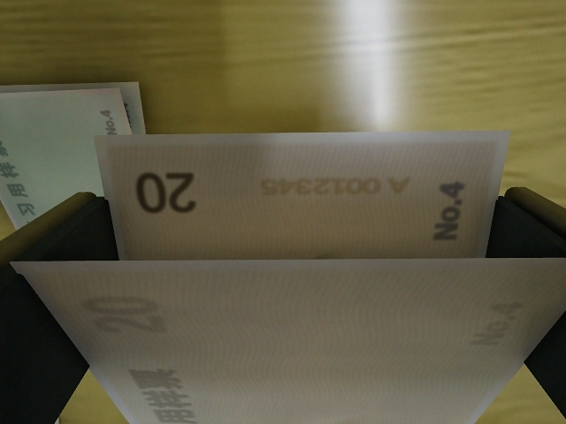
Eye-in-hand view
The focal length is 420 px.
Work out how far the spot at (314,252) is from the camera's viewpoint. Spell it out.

Seventy-five millimetres.

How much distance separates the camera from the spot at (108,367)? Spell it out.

Sixty-five millimetres.

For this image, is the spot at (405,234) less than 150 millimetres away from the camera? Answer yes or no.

Yes.

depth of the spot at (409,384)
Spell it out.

Sixty-nine millimetres.

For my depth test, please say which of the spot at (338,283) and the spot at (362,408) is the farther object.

The spot at (362,408).

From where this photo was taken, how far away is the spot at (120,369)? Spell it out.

Sixty-six millimetres.

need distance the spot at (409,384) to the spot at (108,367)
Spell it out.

Forty-eight millimetres.

